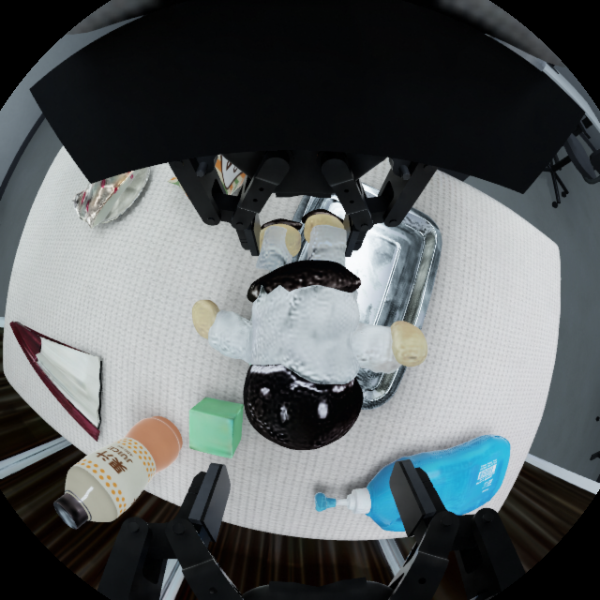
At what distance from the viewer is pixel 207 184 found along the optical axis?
0.121 meters

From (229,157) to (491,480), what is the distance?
1.479ft

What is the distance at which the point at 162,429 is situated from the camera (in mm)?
233

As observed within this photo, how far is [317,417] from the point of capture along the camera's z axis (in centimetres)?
13.7

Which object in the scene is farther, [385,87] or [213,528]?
[213,528]

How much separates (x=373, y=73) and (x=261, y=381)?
15.4cm

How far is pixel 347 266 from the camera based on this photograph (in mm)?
285

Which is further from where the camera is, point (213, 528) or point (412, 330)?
point (412, 330)

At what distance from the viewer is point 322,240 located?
0.168 meters

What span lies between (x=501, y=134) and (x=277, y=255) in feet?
0.504

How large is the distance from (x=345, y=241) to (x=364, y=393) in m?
0.184

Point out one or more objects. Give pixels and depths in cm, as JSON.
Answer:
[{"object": "plush doll", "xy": [289, 335], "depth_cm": 13.8}, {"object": "orange drink bottle", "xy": [161, 444], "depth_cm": 21.5}, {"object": "green cube", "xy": [215, 436], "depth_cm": 21.6}]

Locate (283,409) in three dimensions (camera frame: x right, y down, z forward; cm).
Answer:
(-1.0, 6.6, 13.9)

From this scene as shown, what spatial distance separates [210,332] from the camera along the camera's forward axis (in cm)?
16.9

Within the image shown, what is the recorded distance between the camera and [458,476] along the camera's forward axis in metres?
0.197

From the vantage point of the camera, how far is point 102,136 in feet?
0.078

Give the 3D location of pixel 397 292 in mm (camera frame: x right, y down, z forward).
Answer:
(120, -9, 283)

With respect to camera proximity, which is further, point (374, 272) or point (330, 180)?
point (374, 272)
